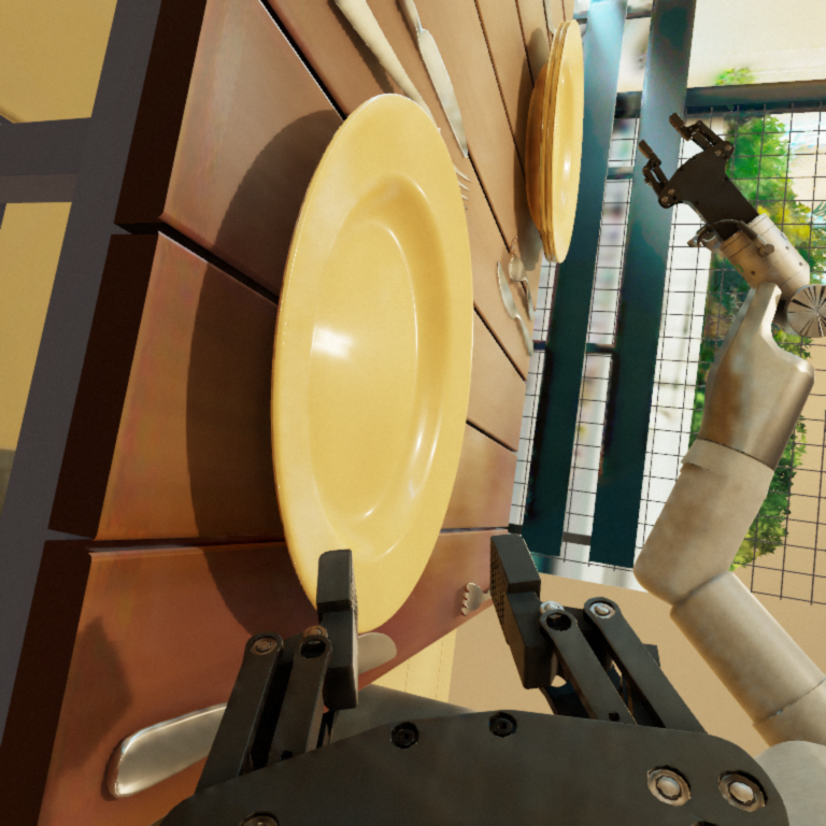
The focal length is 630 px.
Operator: By how much should the gripper move forward to bring its tips level with the point at (408,143)?
Robot: Around 16.2 cm
Operator: does the silver knife at (189,746) fall within 5.8 cm of gripper tips
(Y/N)
Robot: N
Operator: Up or down from the gripper's aim in the wrist cam: how far to the silver fork at (364,23)?
Robot: 13.9 cm up
